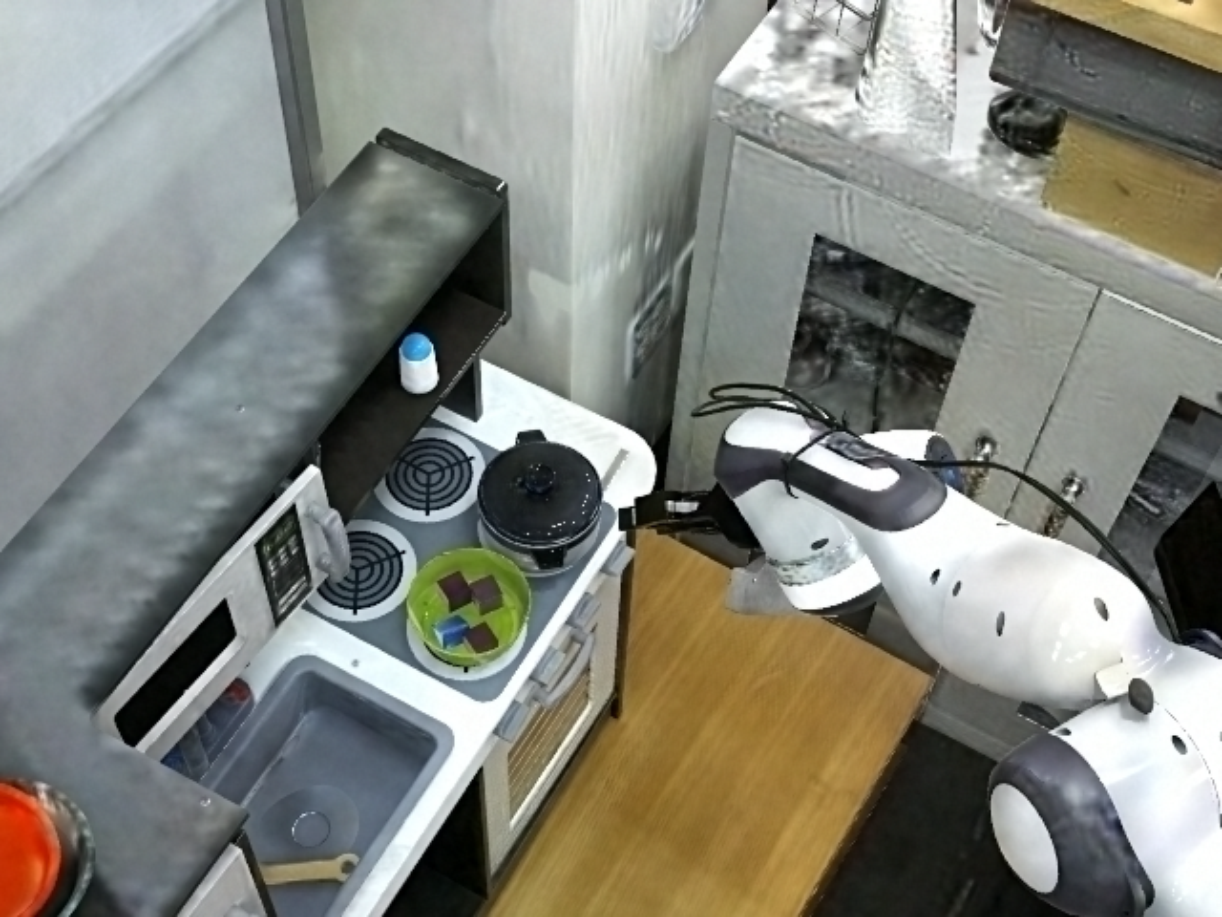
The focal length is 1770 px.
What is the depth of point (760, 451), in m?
1.363
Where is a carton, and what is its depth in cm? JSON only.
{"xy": [1140, 176], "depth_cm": 170.7}
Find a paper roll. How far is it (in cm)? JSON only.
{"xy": [909, 37], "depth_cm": 174.9}
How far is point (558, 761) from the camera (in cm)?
209.1
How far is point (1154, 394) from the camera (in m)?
1.888
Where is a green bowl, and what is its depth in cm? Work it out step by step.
Location: (419, 606)
Endpoints: (427, 646), (512, 561)
Apparent span = √((512 - 427)² + (646 - 561)²) = 120 px
True span ≈ 12.2 cm
Distance from the camera = focal length · true span / apparent span = 1770 · 12.2 / 120 = 179.9 cm
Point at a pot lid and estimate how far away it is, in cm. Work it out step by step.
Location: (560, 505)
Endpoints: (477, 492), (601, 492)
Apparent span = 601 - 477 = 124 px
True span ≈ 12.2 cm
Distance from the camera = focal length · true span / apparent span = 1770 · 12.2 / 124 = 174.1 cm
